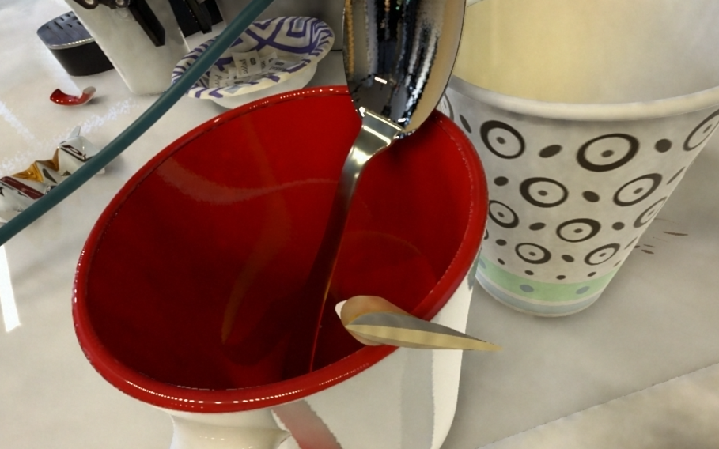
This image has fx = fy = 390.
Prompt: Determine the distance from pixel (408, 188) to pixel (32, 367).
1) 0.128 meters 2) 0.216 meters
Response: 2) 0.216 meters

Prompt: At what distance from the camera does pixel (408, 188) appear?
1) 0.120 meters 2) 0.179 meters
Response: 1) 0.120 meters

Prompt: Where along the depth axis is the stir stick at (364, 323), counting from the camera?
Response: 0.022 meters.

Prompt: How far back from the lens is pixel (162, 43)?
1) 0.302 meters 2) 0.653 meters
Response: 1) 0.302 meters

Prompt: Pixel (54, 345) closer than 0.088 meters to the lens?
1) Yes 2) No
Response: 2) No

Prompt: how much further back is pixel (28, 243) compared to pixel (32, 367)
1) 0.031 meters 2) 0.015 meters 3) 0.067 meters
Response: 3) 0.067 meters

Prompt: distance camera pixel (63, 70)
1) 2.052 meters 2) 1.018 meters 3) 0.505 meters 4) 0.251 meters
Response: 3) 0.505 meters

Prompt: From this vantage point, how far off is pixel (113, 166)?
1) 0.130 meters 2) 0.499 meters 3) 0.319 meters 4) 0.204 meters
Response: 3) 0.319 meters

